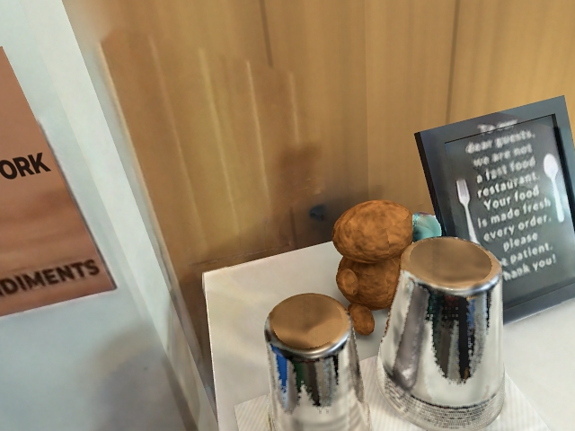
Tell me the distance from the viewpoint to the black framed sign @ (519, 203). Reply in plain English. About 33.4 cm.
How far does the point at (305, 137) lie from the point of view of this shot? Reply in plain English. Its depth is about 43.4 cm.
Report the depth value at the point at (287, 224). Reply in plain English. 48.2 cm.
